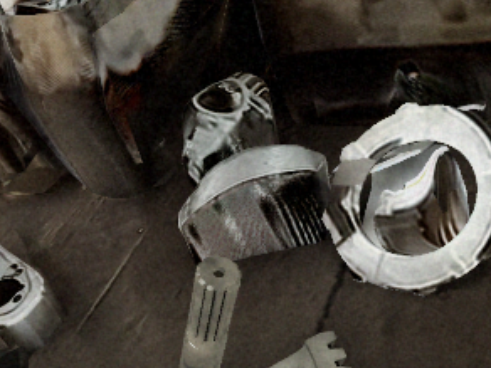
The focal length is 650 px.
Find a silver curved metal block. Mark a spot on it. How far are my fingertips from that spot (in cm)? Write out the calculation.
Where the fingertips would meet: at (268, 339), depth ≈ 14.5 cm
Silver curved metal block: at (251, 184), depth ≈ 36.5 cm
Forward = object depth − fingertip depth = 36.5 − 14.5 = 22.0 cm
Right of the fingertips ≈ 0.1 cm
Down from the fingertips ≈ -6.4 cm
Distance = √(forward² + right² + down²) = √(22.0² + 0.1² + (-6.4)²) = 22.9 cm
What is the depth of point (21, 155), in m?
0.484
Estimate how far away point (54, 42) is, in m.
0.390
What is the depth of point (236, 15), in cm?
50.4
